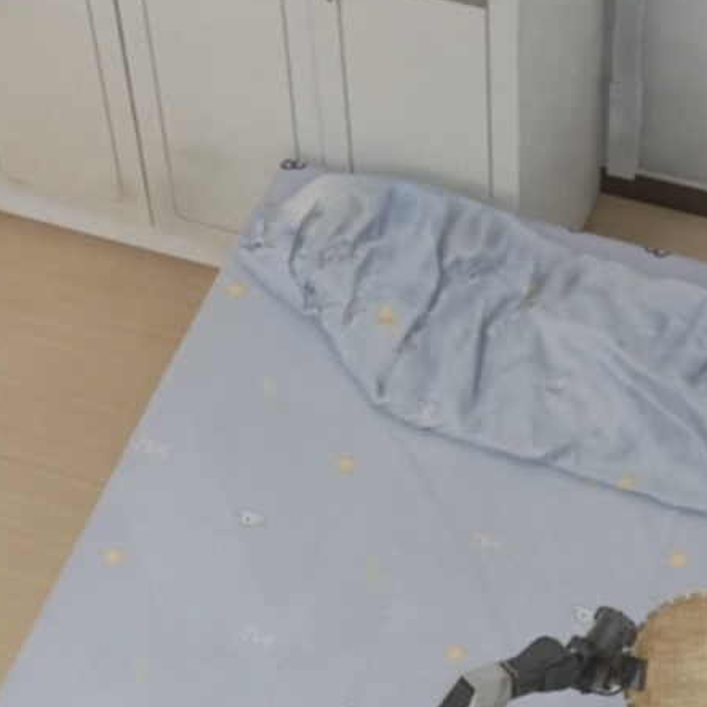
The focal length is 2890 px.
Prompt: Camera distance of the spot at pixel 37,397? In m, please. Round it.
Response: roughly 5.8 metres

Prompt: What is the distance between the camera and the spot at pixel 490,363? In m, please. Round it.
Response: roughly 5.2 metres

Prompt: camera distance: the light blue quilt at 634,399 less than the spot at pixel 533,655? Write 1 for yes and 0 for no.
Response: 0

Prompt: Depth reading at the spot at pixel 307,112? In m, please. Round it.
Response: roughly 5.5 metres

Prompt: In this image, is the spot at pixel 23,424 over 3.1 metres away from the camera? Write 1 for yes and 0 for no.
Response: 1

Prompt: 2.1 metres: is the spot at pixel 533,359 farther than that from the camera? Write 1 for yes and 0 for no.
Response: 1

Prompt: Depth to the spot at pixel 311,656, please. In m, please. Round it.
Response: roughly 4.8 metres

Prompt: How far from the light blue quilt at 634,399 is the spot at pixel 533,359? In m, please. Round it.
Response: roughly 0.2 metres

